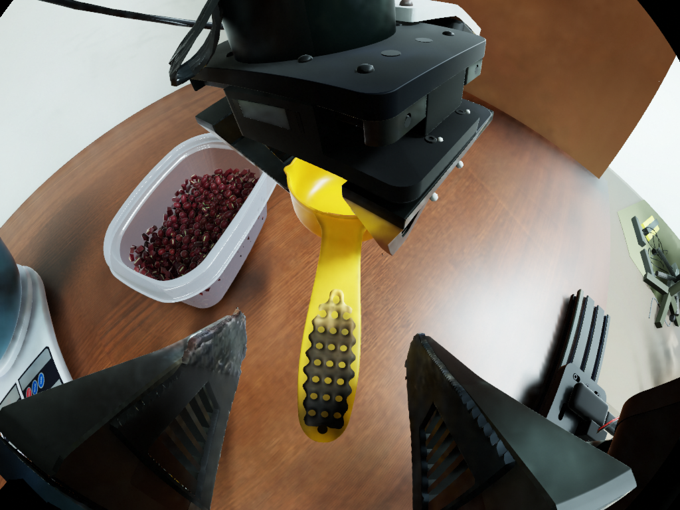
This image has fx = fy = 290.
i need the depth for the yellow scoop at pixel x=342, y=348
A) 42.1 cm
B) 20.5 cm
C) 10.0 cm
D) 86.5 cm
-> C
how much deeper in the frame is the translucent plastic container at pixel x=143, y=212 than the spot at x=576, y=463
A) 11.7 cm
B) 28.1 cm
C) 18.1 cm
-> C
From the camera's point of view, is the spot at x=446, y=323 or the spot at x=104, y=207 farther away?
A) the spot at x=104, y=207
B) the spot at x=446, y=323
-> A
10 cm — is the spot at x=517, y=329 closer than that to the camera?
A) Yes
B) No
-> B
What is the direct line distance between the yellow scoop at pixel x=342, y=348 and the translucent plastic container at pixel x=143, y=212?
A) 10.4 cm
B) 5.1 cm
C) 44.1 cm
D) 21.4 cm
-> D
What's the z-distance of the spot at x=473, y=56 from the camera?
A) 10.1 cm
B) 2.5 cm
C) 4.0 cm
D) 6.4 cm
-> D
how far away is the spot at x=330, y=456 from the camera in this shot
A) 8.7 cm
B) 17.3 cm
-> B
